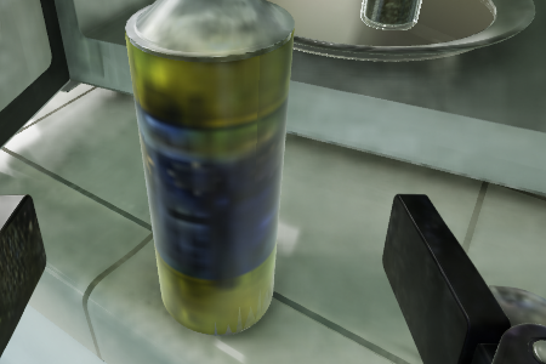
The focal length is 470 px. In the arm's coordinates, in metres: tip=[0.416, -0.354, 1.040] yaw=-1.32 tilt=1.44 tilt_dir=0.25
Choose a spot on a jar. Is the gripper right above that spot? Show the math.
Jar: pixel (402, 0)
Spot straight below the gripper: below the picture
Offset right in the picture ≈ 0.126 m
Offset up in the picture ≈ 0.237 m
Picture right, in the arm's axes = (cos(yaw), sin(yaw)) = (cos(-1.32), sin(-1.32)) = (0.248, -0.969)
Picture up, in the arm's axes = (-sin(yaw), cos(yaw)) = (0.969, 0.248)
Move = offset right * picture right + offset up * picture up = 0.126 * (0.248, -0.969) + 0.237 * (0.969, 0.248) = (0.261, -0.063) m
New position = tip + move = (0.416, -0.354) + (0.261, -0.063) = (0.677, -0.417) m
Distance to move = sqrt(0.261^2 + (-0.063)^2) = 0.268 m
Lined up (within 0.02 m)? 0.268 >= 0.02, so no
